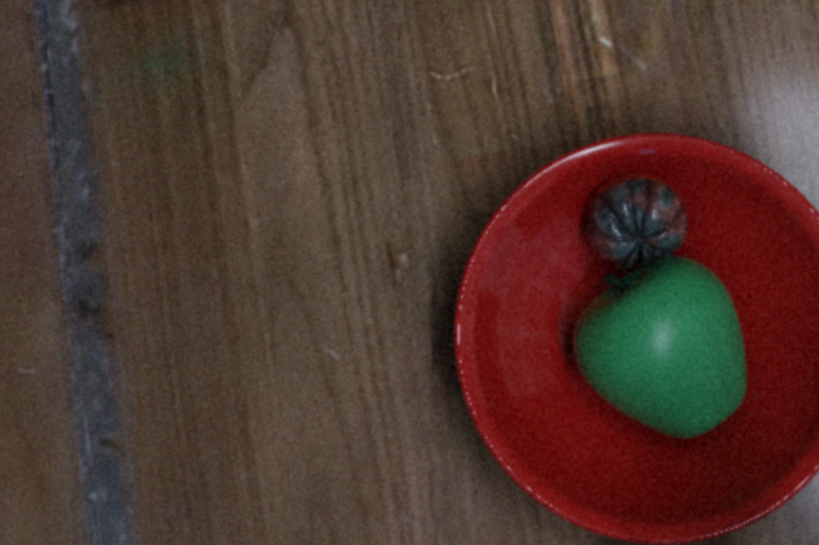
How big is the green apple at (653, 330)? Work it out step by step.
Real span ≈ 7.1 cm
Endpoints: (636, 268), (685, 438)
Apparent span = √((685 − 636)² + (438 − 268)²) = 177 px
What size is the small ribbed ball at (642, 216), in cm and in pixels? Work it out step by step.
Real span ≈ 4.1 cm
Endpoints: (589, 238), (682, 201)
Apparent span = √((682 − 589)² + (238 − 201)²) = 100 px
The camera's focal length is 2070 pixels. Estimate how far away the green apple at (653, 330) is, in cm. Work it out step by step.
Depth = focal length × real span ÷ apparent span = 2070 × 7.1 ÷ 177 = 83.0 cm
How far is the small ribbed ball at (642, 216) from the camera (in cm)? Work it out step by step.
Depth = focal length × real span ÷ apparent span = 2070 × 4.1 ÷ 100 = 84.9 cm
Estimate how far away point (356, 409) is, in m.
0.888
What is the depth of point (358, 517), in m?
0.877
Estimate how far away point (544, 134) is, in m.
0.911
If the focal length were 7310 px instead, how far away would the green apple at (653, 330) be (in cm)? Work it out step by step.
Depth = focal length × real span ÷ apparent span = 7310 × 7.1 ÷ 177 = 293.2 cm
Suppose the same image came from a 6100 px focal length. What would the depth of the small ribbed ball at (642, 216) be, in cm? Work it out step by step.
Depth = focal length × real span ÷ apparent span = 6100 × 4.1 ÷ 100 = 250.1 cm
